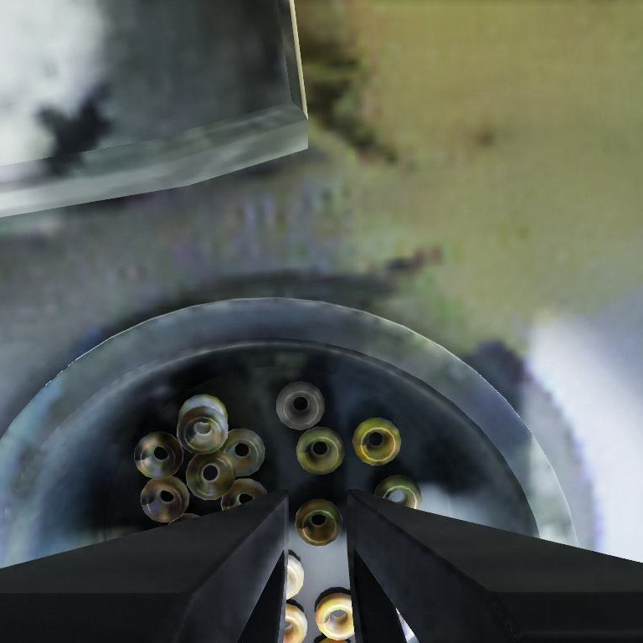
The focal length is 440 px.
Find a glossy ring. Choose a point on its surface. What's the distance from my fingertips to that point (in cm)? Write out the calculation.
Where the fingertips would meet: at (317, 516), depth ≈ 10.2 cm
Glossy ring: at (320, 535), depth ≈ 10.4 cm
Ahead = object depth - fingertip depth = 10.4 - 10.2 = 0.2 cm
Right of the fingertips ≈ 0.1 cm
Down from the fingertips ≈ 0.5 cm
Total distance = sqrt(ahead^2 + right^2 + down^2) = sqrt(0.2^2 + 0.1^2 + 0.5^2) = 0.5 cm
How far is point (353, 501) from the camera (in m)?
0.085
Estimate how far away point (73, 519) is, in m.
0.100
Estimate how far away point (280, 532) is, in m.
0.079
